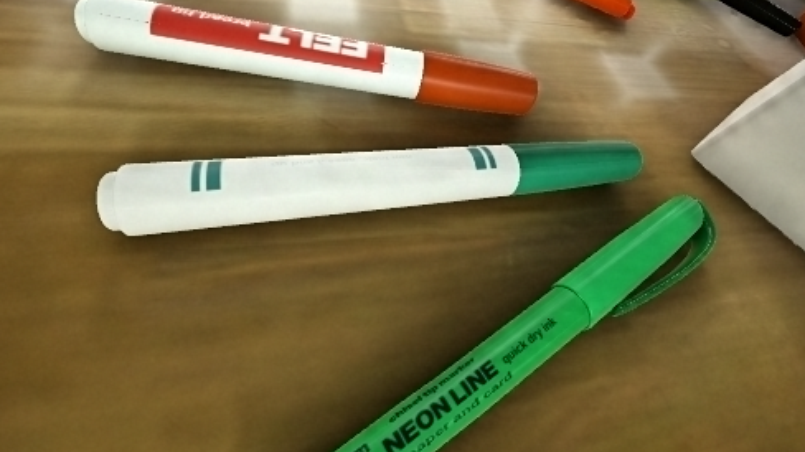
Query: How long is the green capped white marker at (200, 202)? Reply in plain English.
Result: At its longest, the green capped white marker at (200, 202) measures roughly 9.2 centimetres.
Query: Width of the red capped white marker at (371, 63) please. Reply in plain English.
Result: From the image, the width of the red capped white marker at (371, 63) is estimated at 1.4 centimetres.
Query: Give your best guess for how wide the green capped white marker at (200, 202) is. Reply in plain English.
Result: The green capped white marker at (200, 202) is approximately 1.4 centimetres in width.
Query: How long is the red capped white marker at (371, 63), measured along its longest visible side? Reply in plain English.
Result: Along its longest axis, the red capped white marker at (371, 63) measures 9.2 centimetres.
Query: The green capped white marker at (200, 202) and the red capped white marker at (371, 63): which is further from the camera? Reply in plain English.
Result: Between the green capped white marker at (200, 202) and the red capped white marker at (371, 63), the more distant from the lens is the red capped white marker.
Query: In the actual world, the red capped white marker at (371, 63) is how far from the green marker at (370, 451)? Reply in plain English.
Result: Going straight from the red capped white marker at (371, 63) to the green marker at (370, 451) covers 8.9 centimetres.
